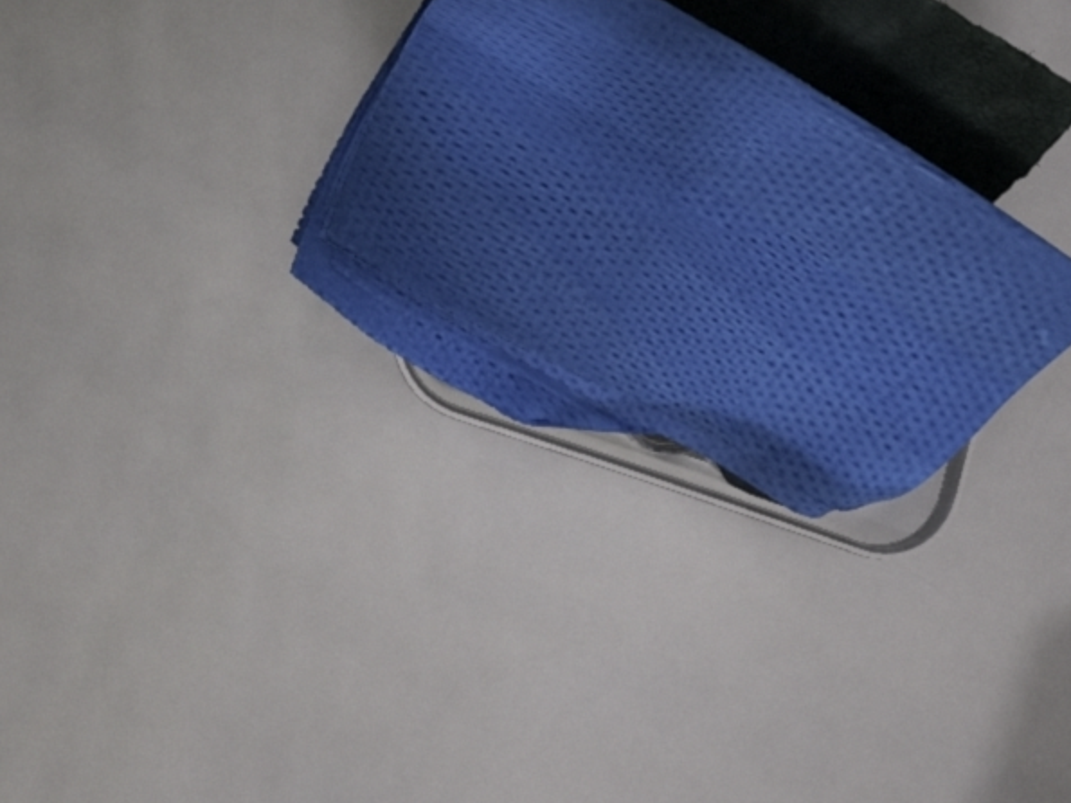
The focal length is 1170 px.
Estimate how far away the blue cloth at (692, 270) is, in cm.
32.7
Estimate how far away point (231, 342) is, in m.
0.357
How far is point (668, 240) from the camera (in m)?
0.324
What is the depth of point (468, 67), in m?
0.303
